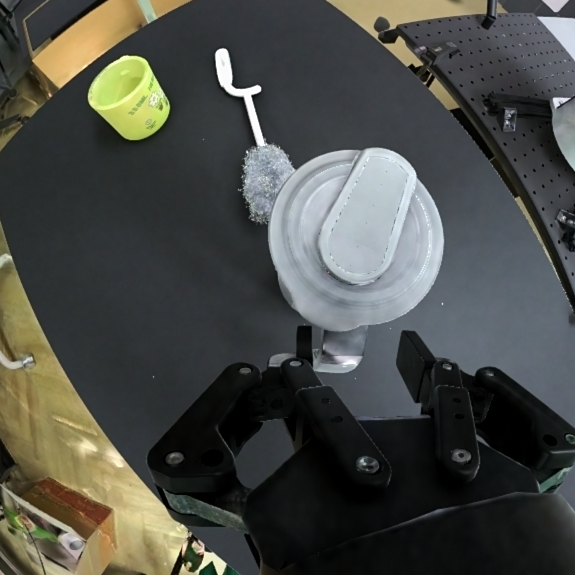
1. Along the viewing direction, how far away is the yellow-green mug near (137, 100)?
316 mm
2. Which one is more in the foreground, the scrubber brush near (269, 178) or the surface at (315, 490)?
the surface at (315, 490)
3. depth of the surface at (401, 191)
142 mm
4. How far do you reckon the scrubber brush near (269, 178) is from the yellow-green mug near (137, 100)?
200 mm
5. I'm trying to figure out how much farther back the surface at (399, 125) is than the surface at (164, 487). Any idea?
323 mm
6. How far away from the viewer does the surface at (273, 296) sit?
378 mm
